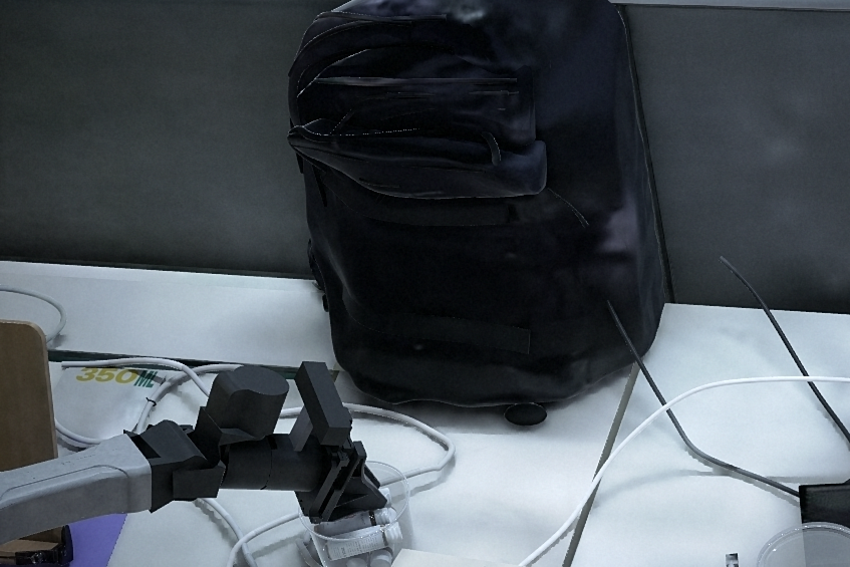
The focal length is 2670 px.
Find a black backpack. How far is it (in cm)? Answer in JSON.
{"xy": [496, 164], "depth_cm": 267.6}
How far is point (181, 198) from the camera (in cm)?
312.0
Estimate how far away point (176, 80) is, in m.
2.99
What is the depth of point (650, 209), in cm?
289.0
